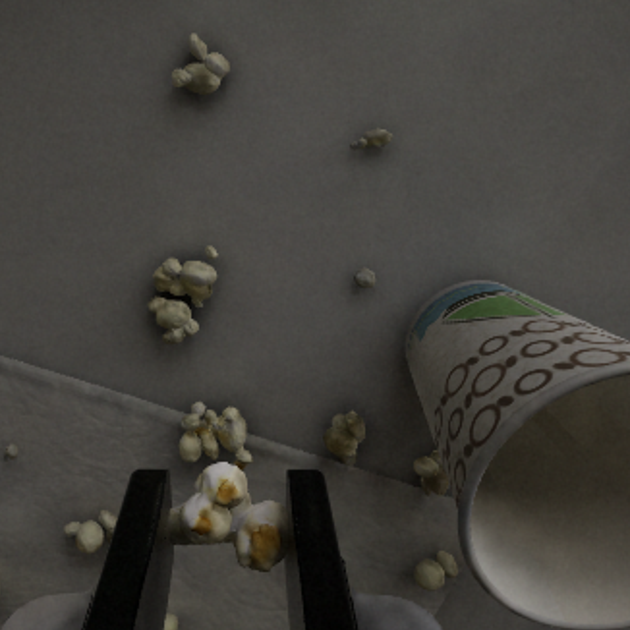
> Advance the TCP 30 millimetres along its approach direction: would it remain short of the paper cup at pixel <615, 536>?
yep
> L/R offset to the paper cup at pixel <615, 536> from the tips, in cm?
13 centimetres right
